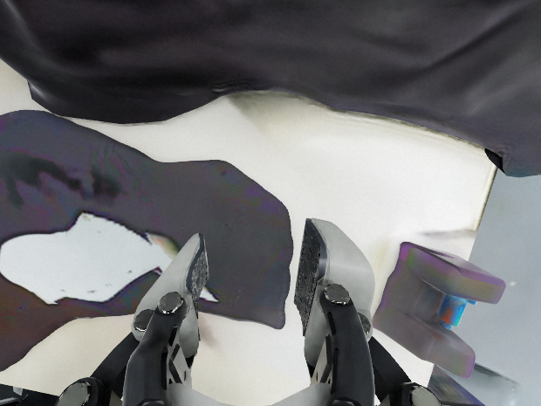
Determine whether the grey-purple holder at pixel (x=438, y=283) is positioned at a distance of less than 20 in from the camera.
yes
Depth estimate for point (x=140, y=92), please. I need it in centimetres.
21.8 cm
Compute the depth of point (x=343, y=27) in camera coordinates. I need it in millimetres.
173 mm
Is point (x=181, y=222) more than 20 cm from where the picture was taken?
yes
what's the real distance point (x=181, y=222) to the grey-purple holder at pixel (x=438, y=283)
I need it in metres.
0.294 m
